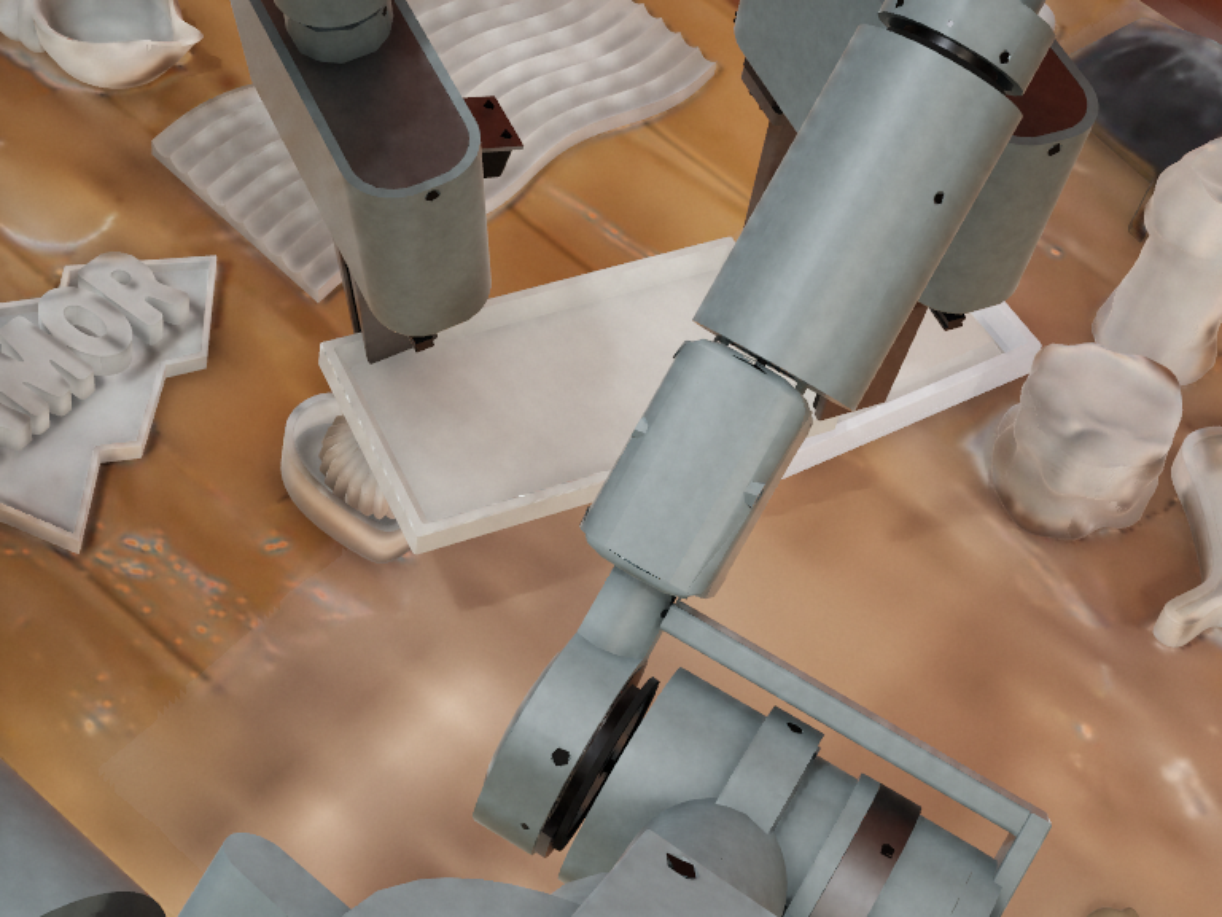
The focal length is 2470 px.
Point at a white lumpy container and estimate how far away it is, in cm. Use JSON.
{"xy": [1101, 401], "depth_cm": 106.6}
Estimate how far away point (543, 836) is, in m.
0.685
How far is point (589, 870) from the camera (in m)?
0.679
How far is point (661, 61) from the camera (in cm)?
122.2
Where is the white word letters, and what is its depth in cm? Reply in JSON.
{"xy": [58, 363], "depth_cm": 103.7}
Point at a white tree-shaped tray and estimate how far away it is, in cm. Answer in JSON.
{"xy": [64, 476], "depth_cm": 101.9}
